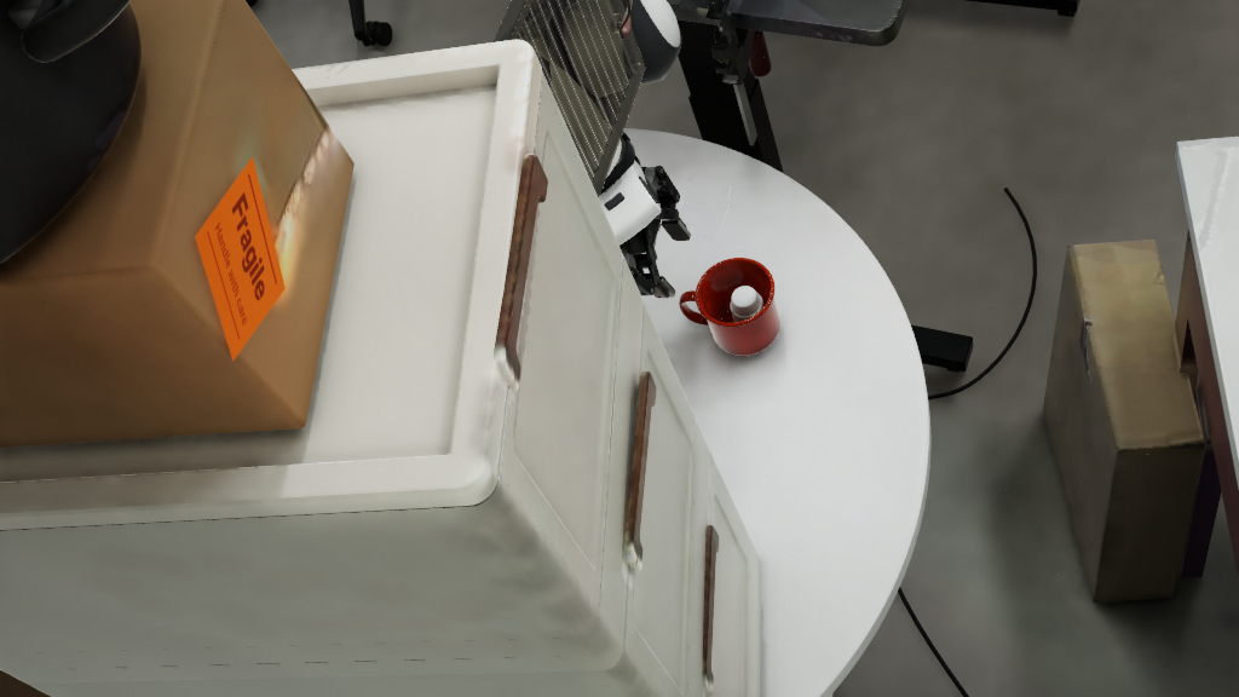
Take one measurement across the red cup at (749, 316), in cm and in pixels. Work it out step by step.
Real span ≈ 11.3 cm
Opposite edges: (705, 272), (774, 341)
Span in the image = √((774 − 705)² + (341 − 272)²) = 98 px
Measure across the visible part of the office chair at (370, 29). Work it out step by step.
Real span ≈ 11.2 cm
Opposite edges: (349, 9), (387, 45)
Span in the image = √((387 − 349)² + (45 − 9)²) = 52 px
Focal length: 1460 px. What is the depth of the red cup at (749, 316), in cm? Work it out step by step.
Depth = focal length × real span ÷ span in the image = 1460 × 11.3 ÷ 98 = 168.3 cm
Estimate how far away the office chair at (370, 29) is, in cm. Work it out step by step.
Depth = focal length × real span ÷ span in the image = 1460 × 11.2 ÷ 52 = 314.5 cm
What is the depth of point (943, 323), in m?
2.493
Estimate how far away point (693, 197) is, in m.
1.821
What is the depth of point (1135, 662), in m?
2.134
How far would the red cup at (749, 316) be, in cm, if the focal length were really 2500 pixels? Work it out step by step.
Depth = focal length × real span ÷ span in the image = 2500 × 11.3 ÷ 98 = 288.3 cm
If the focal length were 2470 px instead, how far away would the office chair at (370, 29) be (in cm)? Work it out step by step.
Depth = focal length × real span ÷ span in the image = 2470 × 11.2 ÷ 52 = 532.0 cm
